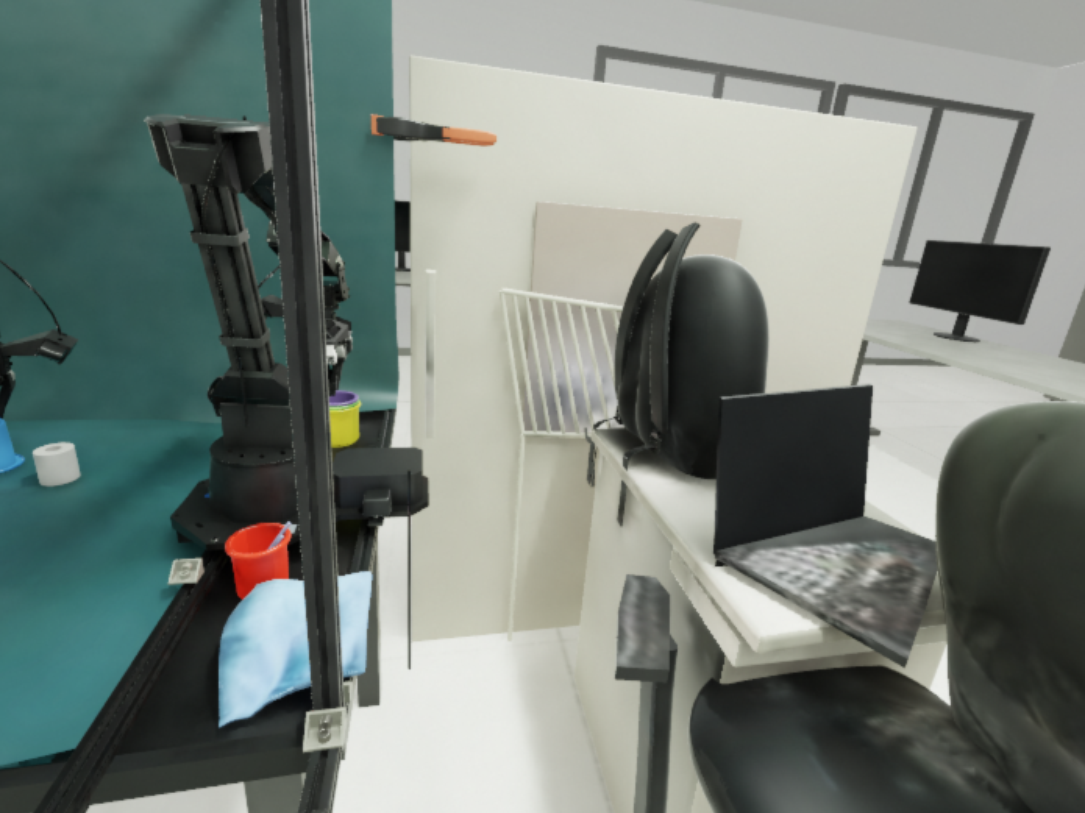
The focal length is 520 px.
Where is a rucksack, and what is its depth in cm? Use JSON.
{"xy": [711, 308], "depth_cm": 87.5}
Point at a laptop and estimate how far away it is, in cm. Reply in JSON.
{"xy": [796, 503], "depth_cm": 75.2}
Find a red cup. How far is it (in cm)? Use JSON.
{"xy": [247, 562], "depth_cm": 53.0}
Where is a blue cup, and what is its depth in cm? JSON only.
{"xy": [2, 451], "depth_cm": 75.5}
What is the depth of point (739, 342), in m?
0.860
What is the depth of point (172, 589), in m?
0.550
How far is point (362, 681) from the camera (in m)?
1.215
